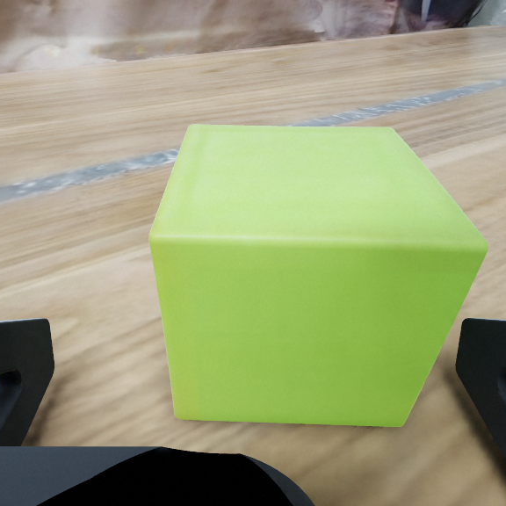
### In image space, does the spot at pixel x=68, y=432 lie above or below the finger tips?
Below

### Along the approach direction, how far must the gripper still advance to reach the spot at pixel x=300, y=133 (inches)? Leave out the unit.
0.7

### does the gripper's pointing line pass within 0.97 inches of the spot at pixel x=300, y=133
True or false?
False

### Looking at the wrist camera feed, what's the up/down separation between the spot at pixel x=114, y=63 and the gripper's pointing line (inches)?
up by 5.4

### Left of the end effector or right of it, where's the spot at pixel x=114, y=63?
left

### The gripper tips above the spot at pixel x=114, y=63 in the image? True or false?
False

